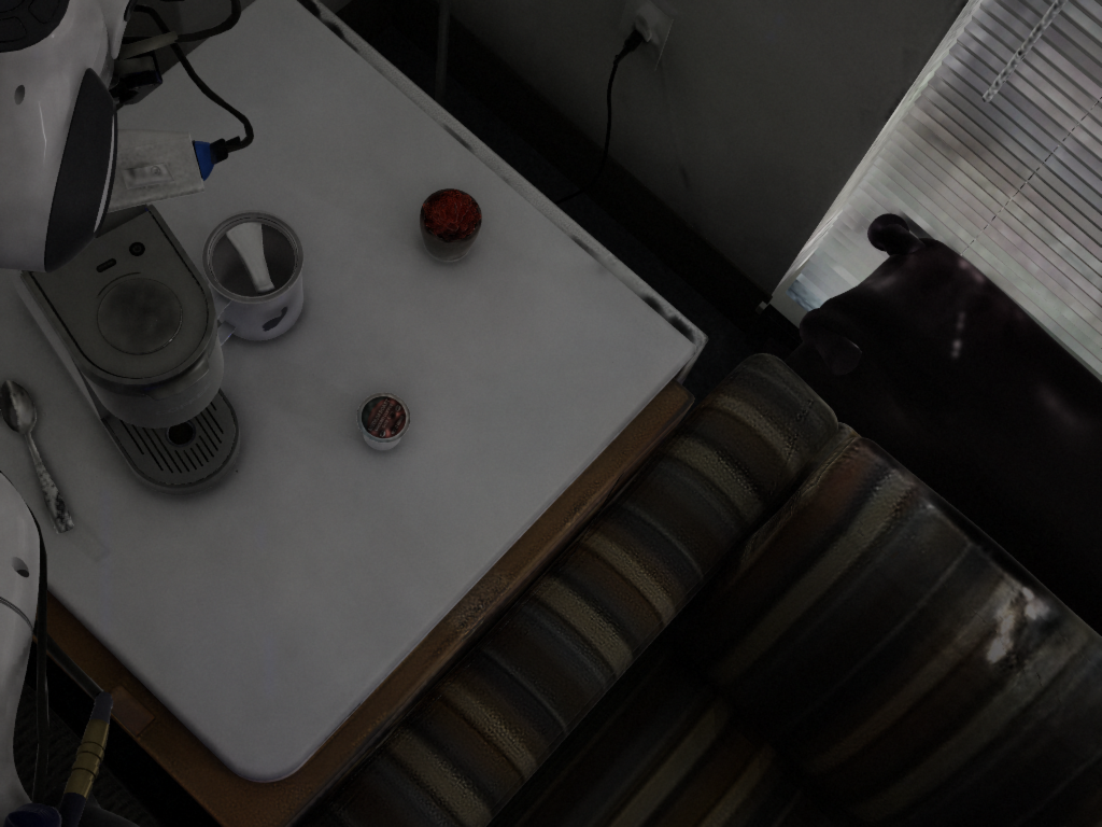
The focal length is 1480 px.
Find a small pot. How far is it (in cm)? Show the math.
Position in the image: (450, 209)
Edge pixels: (450, 188), (450, 262)
Apparent size = 262 - 188 = 74 px
Physical size ~ 7.8 cm
Depth = focal length * physical size / apparent size = 1480 * 7.8 / 74 = 156.0 cm
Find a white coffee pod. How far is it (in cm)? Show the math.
Position in the image: (387, 424)
Edge pixels: (360, 431), (407, 408)
Apparent size = sqrt((407 - 360)**2 + (431 - 408)**2) = 52 px
Physical size ~ 5.0 cm
Depth = focal length * physical size / apparent size = 1480 * 5.0 / 52 = 142.3 cm
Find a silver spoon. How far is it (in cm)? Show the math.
Position in the image: (15, 401)
Edge pixels: (4, 381), (72, 528)
Apparent size = sqrt((72 - 4)**2 + (528 - 381)**2) = 162 px
Physical size ~ 15.8 cm
Depth = focal length * physical size / apparent size = 1480 * 15.8 / 162 = 144.3 cm
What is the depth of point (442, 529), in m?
1.41
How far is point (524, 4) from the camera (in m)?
2.05
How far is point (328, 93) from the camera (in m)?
1.55
